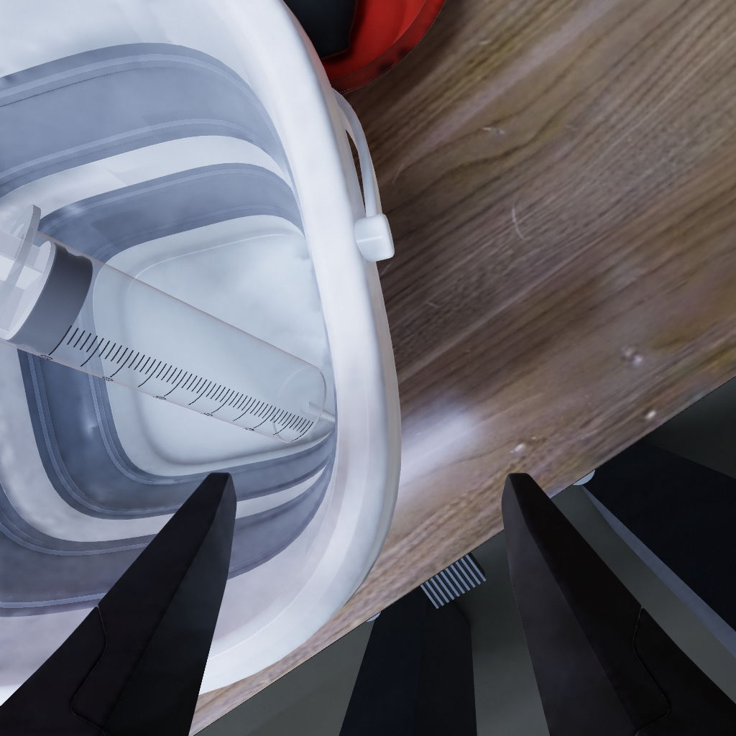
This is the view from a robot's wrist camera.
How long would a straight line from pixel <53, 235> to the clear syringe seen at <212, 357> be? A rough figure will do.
13 centimetres

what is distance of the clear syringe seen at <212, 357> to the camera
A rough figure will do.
27 centimetres

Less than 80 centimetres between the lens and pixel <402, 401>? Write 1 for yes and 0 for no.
1

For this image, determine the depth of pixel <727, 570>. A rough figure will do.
56 centimetres

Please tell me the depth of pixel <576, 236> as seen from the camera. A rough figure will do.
34 centimetres

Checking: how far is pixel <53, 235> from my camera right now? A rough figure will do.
31 centimetres

